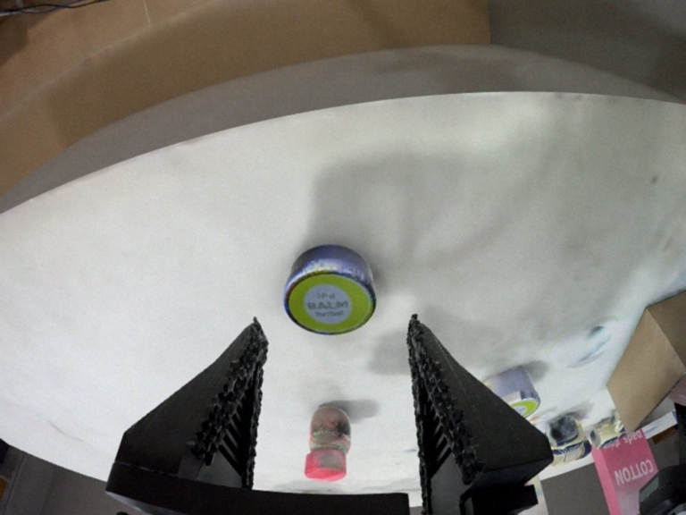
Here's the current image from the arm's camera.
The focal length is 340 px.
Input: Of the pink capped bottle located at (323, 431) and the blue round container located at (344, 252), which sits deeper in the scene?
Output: the pink capped bottle
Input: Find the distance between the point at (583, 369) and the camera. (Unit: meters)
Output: ~0.220m
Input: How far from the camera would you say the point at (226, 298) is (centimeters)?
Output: ~16.6cm
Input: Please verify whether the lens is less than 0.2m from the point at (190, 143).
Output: yes
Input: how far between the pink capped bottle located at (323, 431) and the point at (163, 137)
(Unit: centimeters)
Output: ~47.9cm
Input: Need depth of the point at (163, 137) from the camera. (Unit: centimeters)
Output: ~46.6cm
